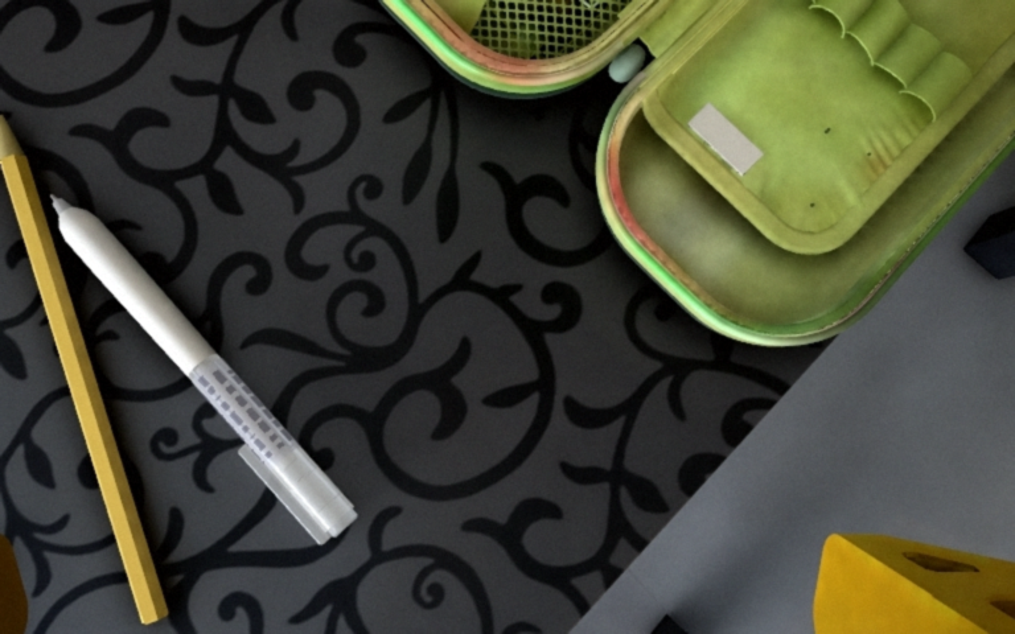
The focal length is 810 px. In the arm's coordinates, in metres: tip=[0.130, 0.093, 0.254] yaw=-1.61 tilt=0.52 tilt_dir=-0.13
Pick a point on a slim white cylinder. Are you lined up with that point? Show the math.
Slim white cylinder: pixel (197, 357)
Where the gripper would land: (444, 475)
Offset right in the image ≈ -0.075 m
Offset up in the image ≈ 0.037 m
Image right, in the arm's axes = (cos(yaw), sin(yaw)) = (cos(-1.61), sin(-1.61)) = (-0.039, -0.999)
Image up, in the arm's axes = (-sin(yaw), cos(yaw)) = (0.999, -0.039)
Move = offset right × image right + offset up × image up = -0.075 × (-0.039, -0.999) + 0.037 × (0.999, -0.039) = (0.040, 0.073) m
Goal = tip + move = (0.130, 0.093) + (0.040, 0.073) = (0.170, 0.166) m
Length of the move = √(0.040² + 0.073²) = 0.083 m
Lined up (within 0.02 m)? 0.083 ≥ 0.02, so no
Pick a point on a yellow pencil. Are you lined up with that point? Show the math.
Yellow pencil: pixel (49, 260)
Where the gripper would land: (444, 475)
Offset right in the image ≈ -0.123 m
Offset up in the image ≈ 0.066 m
Image right, in the arm's axes = (cos(yaw), sin(yaw)) = (cos(-1.61), sin(-1.61)) = (-0.039, -0.999)
Image up, in the arm's axes = (-sin(yaw), cos(yaw)) = (0.999, -0.039)
Move = offset right × image right + offset up × image up = -0.123 × (-0.039, -0.999) + 0.066 × (0.999, -0.039) = (0.071, 0.120) m
Goal = tip + move = (0.130, 0.093) + (0.071, 0.120) = (0.201, 0.213) m
Length of the move = √(0.071² + 0.120²) = 0.139 m
Lined up (within 0.02 m)? 0.139 ≥ 0.02, so no
